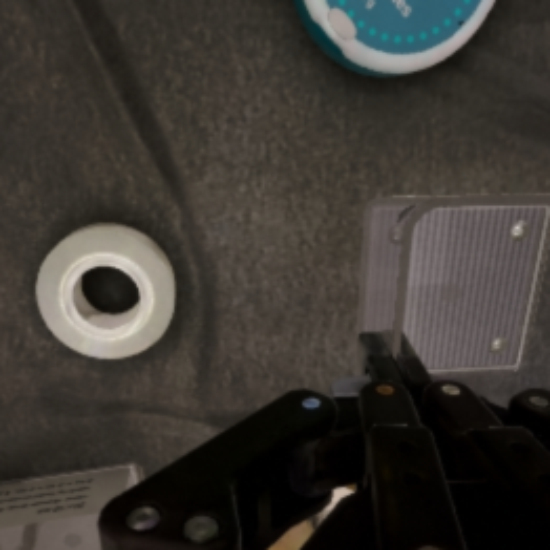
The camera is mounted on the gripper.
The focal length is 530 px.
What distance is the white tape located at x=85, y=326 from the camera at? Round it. 21 cm
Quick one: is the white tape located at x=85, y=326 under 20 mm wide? no
